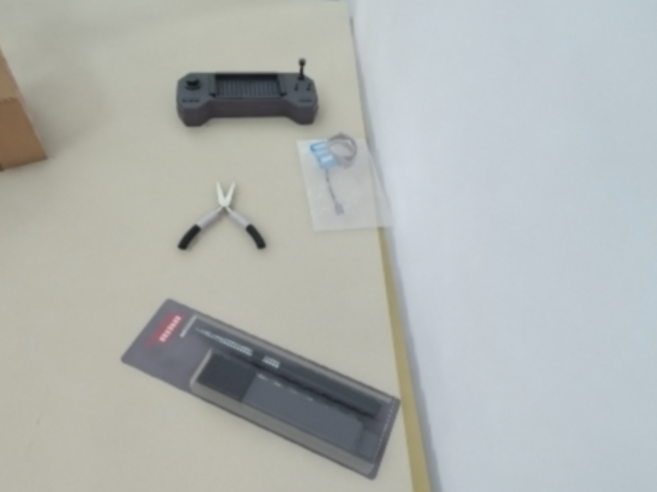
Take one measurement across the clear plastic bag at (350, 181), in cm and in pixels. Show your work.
Actual size ≈ 11.2 cm
Endpoints: (305, 190), (378, 176)
Size in the image = sqrt((378 - 305)^2 + (190 - 176)^2) = 74 px
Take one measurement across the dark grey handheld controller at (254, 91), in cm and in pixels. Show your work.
Actual size ≈ 21.5 cm
Endpoints: (176, 93), (315, 91)
Size in the image = sqrt((315 - 176)^2 + (93 - 91)^2) = 139 px
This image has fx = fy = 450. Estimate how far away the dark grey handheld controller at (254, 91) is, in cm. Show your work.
Distance = focal length * actual size / size in the image = 450 * 21.5 / 139 = 69.6 cm
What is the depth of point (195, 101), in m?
0.670
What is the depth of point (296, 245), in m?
0.572
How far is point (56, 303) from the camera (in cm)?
49.3
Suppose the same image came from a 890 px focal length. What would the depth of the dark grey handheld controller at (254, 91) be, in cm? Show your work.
Distance = focal length * actual size / size in the image = 890 * 21.5 / 139 = 137.7 cm
